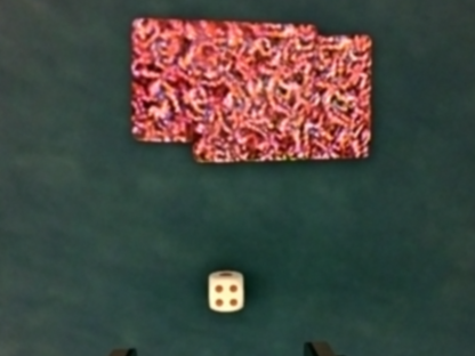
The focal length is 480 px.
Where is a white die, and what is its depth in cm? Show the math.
Pixel: (222, 286)
Opposite edges: (226, 271), (226, 311)
Apparent size = 311 - 271 = 40 px
Physical size ≈ 2.0 cm
Distance = focal length · physical size / apparent size = 480 · 2.0 / 40 = 24.0 cm
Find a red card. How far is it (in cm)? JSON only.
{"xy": [162, 100], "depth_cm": 22.9}
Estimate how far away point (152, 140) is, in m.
0.235
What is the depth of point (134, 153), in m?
0.236
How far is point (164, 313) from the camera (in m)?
0.253
